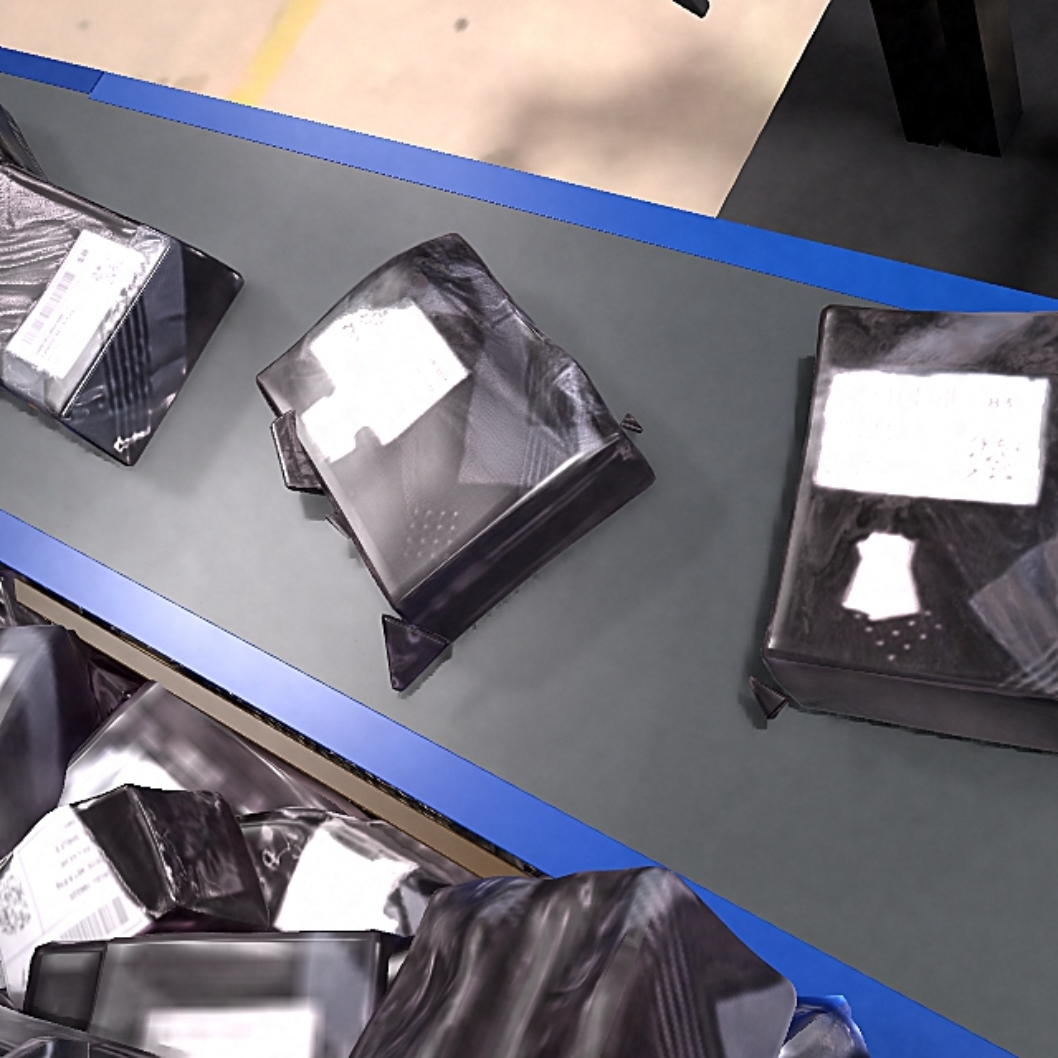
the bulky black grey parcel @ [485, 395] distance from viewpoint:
1.2 metres.
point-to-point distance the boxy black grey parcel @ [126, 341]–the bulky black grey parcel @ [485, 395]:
0.4 metres.
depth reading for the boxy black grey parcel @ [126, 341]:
1.4 metres.
